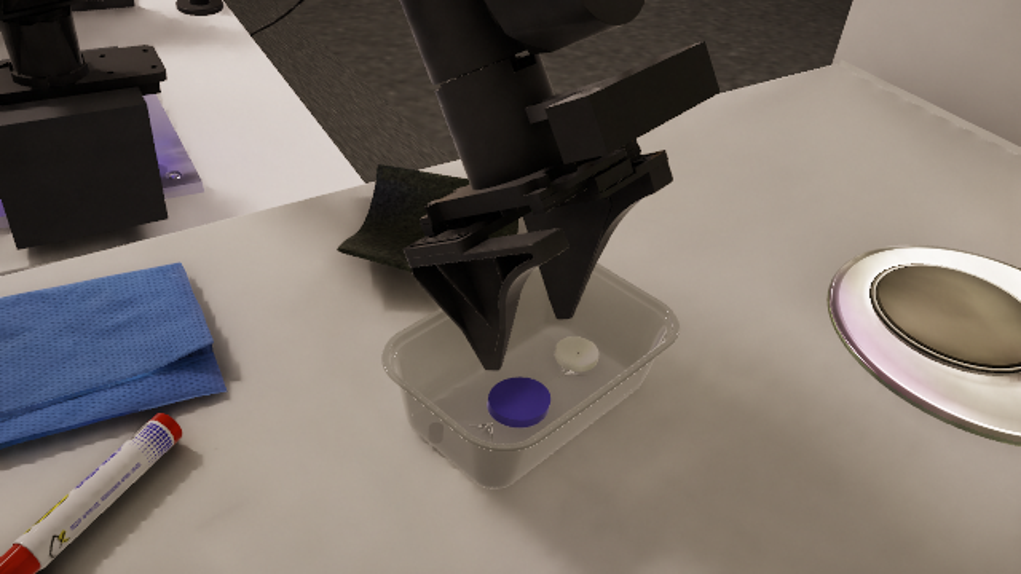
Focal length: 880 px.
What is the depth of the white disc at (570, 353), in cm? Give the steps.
Actual size ≈ 2.9 cm
Edge pixels: (555, 353), (598, 353)
Apparent size = 598 - 555 = 43 px
Distance = focal length * actual size / apparent size = 880 * 2.9 / 43 = 59.3 cm
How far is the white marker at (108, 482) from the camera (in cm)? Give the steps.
Actual size ≈ 9.7 cm
Edge pixels: (30, 553), (176, 422)
Apparent size = sqrt((176 - 30)^2 + (553 - 422)^2) = 196 px
Distance = focal length * actual size / apparent size = 880 * 9.7 / 196 = 43.6 cm
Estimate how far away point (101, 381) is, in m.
0.525
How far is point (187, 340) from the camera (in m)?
0.547
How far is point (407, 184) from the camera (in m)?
0.715
